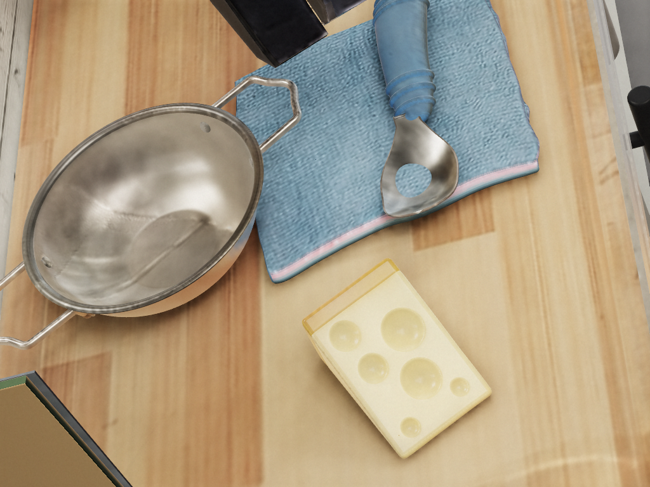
What depth would a depth sensor at the camera report for the cheese wedge at pixel (395, 335)?
61.1 centimeters.
For this image, determine the depth of the silver metal bowl at pixel (143, 239).
70.5 centimeters.
Looking at this photo, what's the depth of the spoon at pixel (410, 86)?
67.8 centimeters.
Can you tell how far point (396, 23) is from the camera?
69.6 centimeters.
Checking: how far is the cheese wedge at pixel (395, 335) from the silver metal bowl at pixel (143, 239)?
13.5 centimeters.
So how far is point (215, 164) from the spoon at pixel (410, 86)?
8.2 centimeters.
How far is point (434, 64) from me, looking through this camera?
69.6 centimeters.
